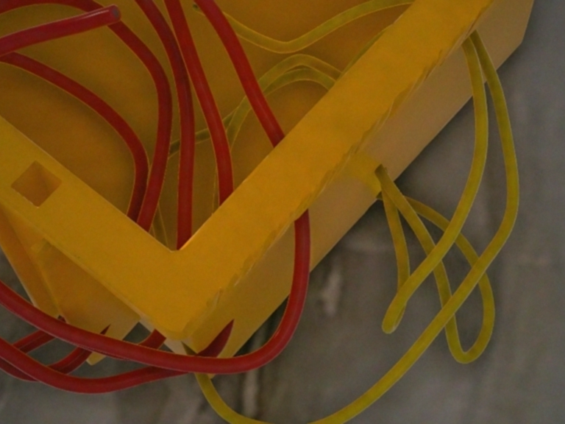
Query: Say how far the yellow cable at pixel (389, 193) is from the red cable at pixel (160, 369). In centimetres, please. Roughly is fine. Reply in plain English.
Result: distance from the yellow cable at pixel (389, 193) to the red cable at pixel (160, 369) is roughly 6 centimeters
Query: I'd like to know the distance between the spot at (499, 196) and the spot at (283, 49). In centimetres, please. Roughly is fine. Reply in plain English.
Result: The distance separating the spot at (499, 196) and the spot at (283, 49) is roughly 6 centimeters.
Query: Let me check the distance from the spot at (95, 163) to the spot at (191, 345). In centimetres, please. Roughly is fine. Reply in plain English.
Result: The direct distance between the spot at (95, 163) and the spot at (191, 345) works out to 6 centimeters.
